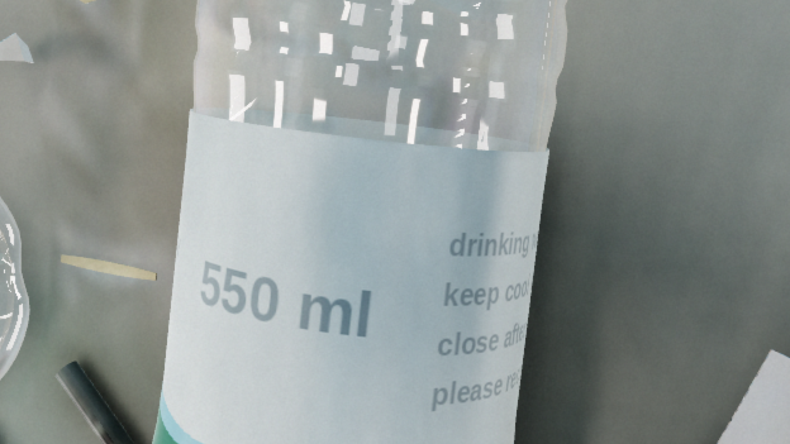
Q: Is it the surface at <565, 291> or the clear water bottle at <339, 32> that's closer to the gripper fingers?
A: The clear water bottle at <339, 32>
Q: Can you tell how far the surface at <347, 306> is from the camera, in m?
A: Roughly 0.162 meters
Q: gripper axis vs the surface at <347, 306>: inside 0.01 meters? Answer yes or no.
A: No
